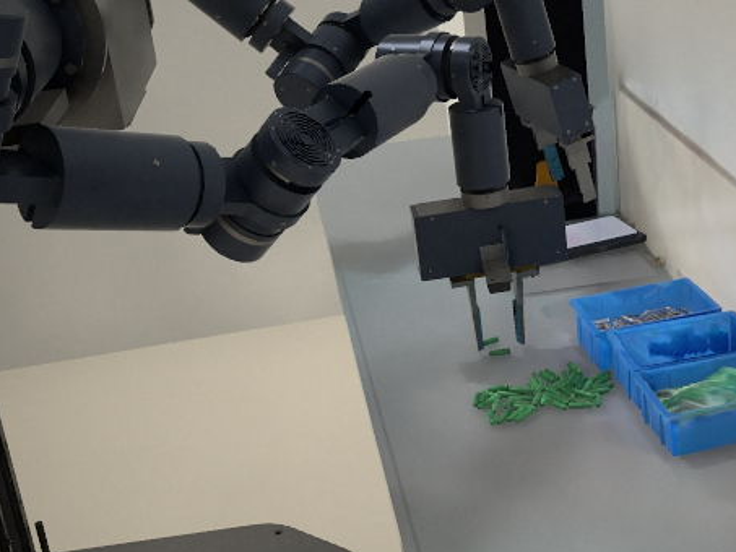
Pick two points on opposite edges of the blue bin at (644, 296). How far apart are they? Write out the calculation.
Physical size ≈ 16.0 cm
Edges: (576, 336), (721, 309)
Size in the image = sqrt((721 - 576)^2 + (336 - 309)^2) = 147 px
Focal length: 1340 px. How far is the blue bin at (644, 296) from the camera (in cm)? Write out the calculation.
Distance = focal length * physical size / size in the image = 1340 * 16.0 / 147 = 145.9 cm
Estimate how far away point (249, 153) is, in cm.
116.2
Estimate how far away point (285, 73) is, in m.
1.683
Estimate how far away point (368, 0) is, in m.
1.692
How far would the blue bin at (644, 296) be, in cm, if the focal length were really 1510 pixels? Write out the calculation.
Distance = focal length * physical size / size in the image = 1510 * 16.0 / 147 = 164.4 cm
